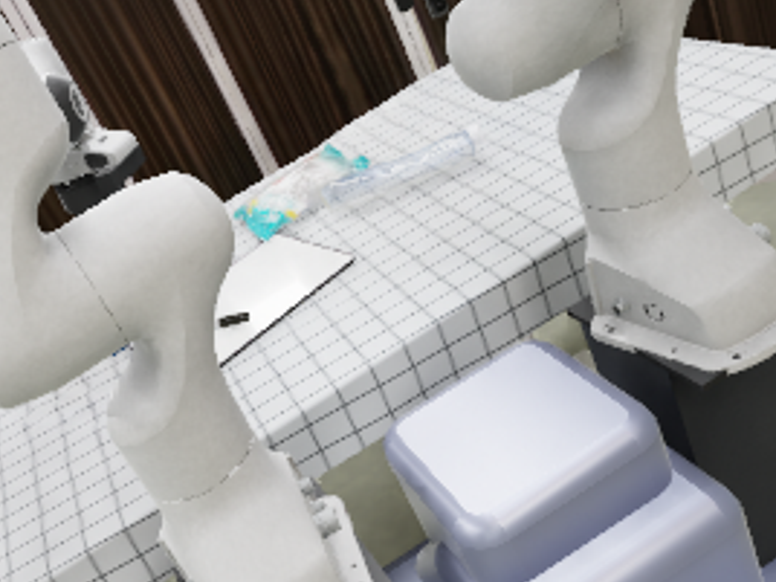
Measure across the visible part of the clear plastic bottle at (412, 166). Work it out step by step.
True size ≈ 24.7 cm
Edge pixels: (321, 202), (474, 143)
Size in the image = √((474 − 321)² + (202 − 143)²) = 164 px
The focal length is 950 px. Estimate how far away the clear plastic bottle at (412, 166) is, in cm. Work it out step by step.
Depth = focal length × true size / size in the image = 950 × 24.7 / 164 = 143.1 cm
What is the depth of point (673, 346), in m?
0.91
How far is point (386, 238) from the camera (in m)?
1.36
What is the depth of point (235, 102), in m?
2.17
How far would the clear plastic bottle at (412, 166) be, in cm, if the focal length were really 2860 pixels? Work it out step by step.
Depth = focal length × true size / size in the image = 2860 × 24.7 / 164 = 430.7 cm
